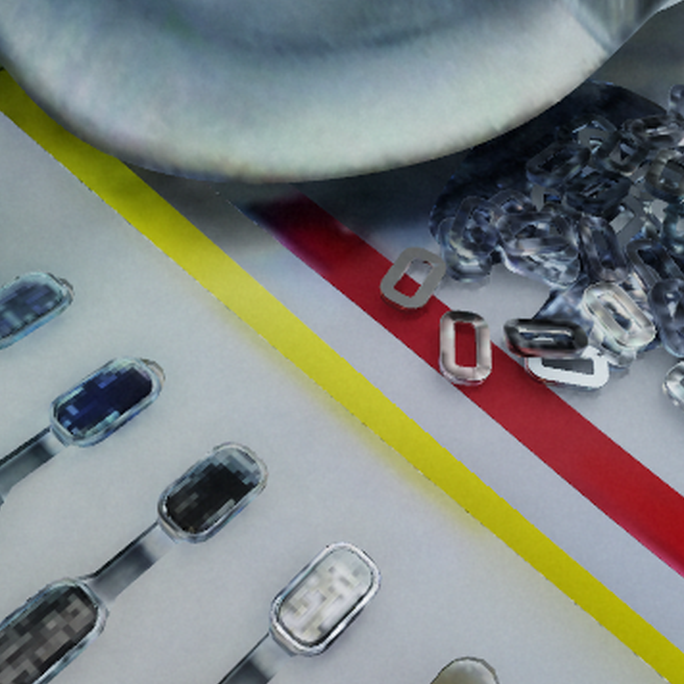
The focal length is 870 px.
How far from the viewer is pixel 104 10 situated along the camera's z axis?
0.515ft

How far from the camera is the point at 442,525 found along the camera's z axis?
119mm

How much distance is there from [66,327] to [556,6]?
116mm

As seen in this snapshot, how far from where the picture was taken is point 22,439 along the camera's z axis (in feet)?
0.388

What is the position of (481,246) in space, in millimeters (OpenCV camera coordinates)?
(28, -19, 172)

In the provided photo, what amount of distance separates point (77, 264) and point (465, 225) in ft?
0.254

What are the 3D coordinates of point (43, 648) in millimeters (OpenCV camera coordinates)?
(-34, 35, 102)

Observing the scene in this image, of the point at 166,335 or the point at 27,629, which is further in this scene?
the point at 166,335

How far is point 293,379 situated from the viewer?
130 millimetres

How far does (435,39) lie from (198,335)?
78mm

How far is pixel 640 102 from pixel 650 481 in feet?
0.357

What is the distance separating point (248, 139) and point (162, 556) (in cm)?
7.8

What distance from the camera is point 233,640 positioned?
0.349ft

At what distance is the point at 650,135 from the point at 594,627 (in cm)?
12.0

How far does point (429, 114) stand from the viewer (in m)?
0.167

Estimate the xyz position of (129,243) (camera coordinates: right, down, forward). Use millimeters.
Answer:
(-34, -16, 141)

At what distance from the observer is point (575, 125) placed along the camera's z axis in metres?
0.203

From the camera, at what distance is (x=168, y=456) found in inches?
4.71

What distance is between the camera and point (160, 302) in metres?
0.135
